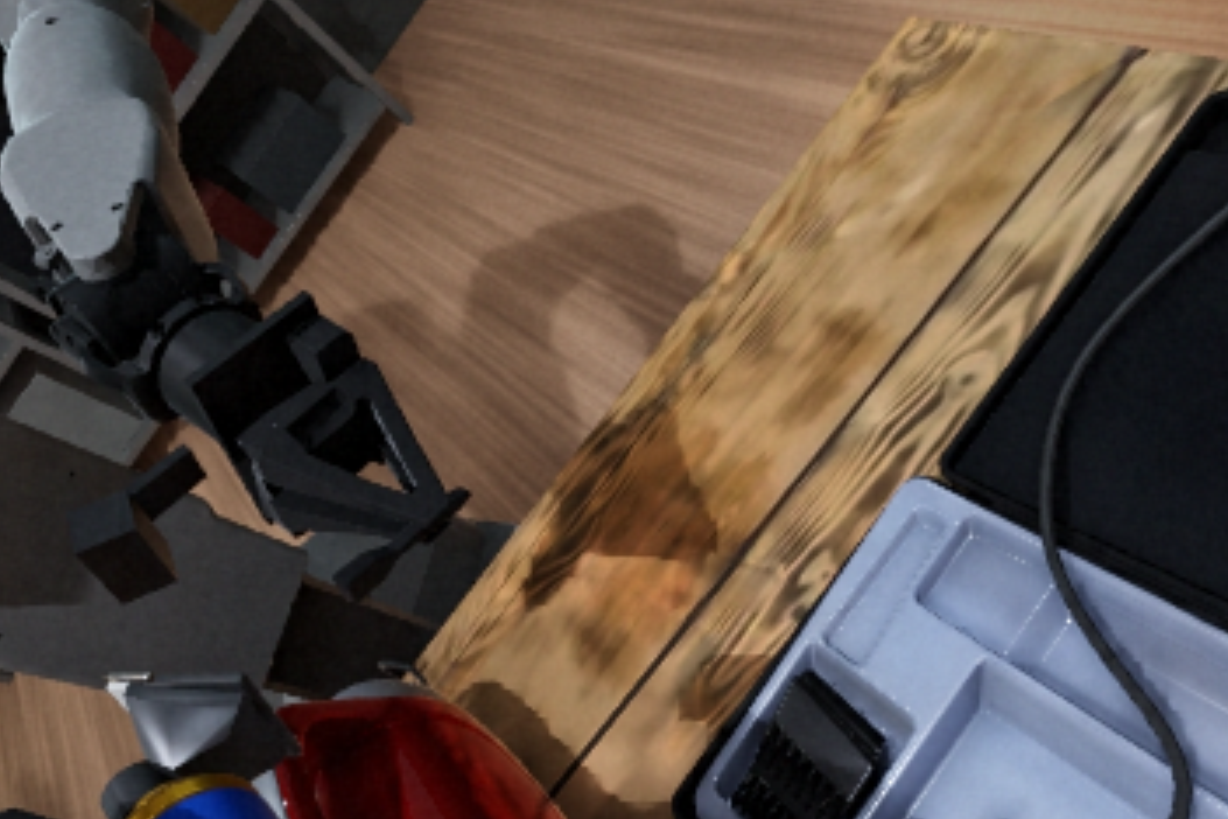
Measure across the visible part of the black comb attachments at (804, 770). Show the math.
Real size: about 5.1 cm
Opposite edges: (760, 742), (852, 800)
Apparent size = sqrt((852 - 760)^2 + (800 - 742)^2) = 109 px
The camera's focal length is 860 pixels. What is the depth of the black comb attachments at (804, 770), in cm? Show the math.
Distance = focal length * real size / apparent size = 860 * 5.1 / 109 = 40.2 cm
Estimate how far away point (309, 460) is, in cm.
35.2
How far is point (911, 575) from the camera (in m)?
0.407
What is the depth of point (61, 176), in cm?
45.5
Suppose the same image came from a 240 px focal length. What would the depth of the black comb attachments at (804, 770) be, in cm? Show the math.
Distance = focal length * real size / apparent size = 240 * 5.1 / 109 = 11.2 cm
